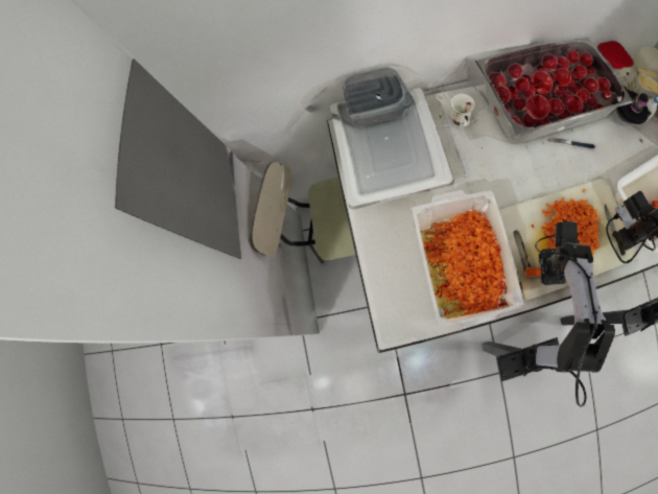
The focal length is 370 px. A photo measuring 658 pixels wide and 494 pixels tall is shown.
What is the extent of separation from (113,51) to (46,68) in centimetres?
24.6

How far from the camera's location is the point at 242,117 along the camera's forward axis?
4.164 ft

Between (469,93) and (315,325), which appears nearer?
(469,93)

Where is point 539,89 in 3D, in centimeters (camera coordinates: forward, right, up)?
(107.9, 72.6, 55.5)

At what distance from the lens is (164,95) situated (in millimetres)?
930

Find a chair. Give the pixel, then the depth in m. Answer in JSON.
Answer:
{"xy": [273, 209], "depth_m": 1.464}

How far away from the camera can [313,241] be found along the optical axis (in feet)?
5.443

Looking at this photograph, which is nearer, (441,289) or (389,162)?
(441,289)

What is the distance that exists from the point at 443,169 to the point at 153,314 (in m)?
0.904

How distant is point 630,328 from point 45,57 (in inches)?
66.43

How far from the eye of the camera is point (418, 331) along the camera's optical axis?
1.117 meters

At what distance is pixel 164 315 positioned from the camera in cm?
78.7

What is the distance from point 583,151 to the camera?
108.9cm

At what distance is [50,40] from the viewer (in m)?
0.514

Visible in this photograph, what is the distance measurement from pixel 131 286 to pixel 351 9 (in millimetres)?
882

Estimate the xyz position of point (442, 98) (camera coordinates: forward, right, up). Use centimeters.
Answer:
(125.7, 41.0, 54.7)

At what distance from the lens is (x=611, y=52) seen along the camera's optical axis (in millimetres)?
1018

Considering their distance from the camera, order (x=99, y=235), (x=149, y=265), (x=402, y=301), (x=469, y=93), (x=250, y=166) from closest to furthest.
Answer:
(x=99, y=235)
(x=149, y=265)
(x=402, y=301)
(x=469, y=93)
(x=250, y=166)

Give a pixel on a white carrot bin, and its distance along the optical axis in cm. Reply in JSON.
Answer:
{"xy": [654, 173], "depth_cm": 99.1}
